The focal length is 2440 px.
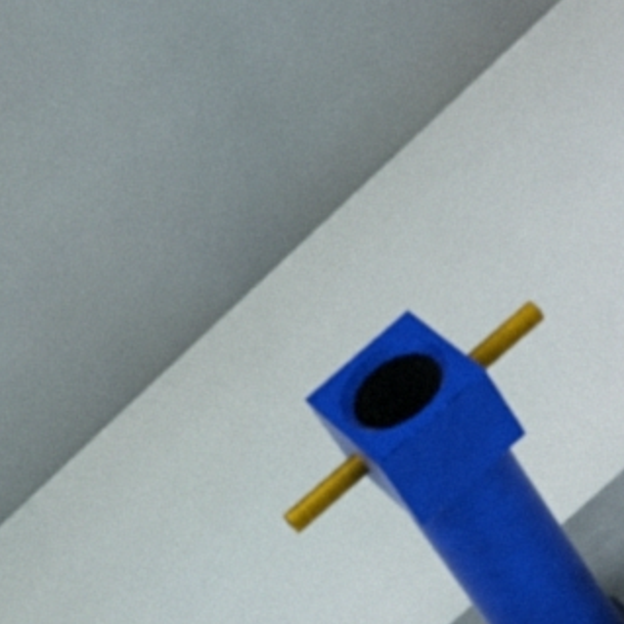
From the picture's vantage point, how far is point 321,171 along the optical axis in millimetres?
741

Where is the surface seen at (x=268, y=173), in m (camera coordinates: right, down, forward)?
(-0.013, -0.041, 0.731)

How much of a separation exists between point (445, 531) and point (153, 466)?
22.2 centimetres

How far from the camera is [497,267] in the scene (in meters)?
0.690

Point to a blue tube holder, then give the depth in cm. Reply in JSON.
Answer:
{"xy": [439, 456], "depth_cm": 47.4}

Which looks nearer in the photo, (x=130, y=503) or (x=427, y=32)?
(x=130, y=503)

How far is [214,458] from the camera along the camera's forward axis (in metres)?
0.691

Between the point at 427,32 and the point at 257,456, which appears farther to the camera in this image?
the point at 427,32

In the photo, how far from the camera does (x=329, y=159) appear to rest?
2.433 feet

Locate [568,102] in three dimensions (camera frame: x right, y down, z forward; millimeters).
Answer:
(76, -62, 725)

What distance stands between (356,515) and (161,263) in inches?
4.50

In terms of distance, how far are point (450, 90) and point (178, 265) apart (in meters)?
0.105

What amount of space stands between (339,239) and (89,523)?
0.114 m

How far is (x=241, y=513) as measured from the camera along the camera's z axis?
0.670m

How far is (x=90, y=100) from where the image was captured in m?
0.688

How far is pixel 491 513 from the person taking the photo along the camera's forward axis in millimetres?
490

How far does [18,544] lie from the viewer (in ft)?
2.318
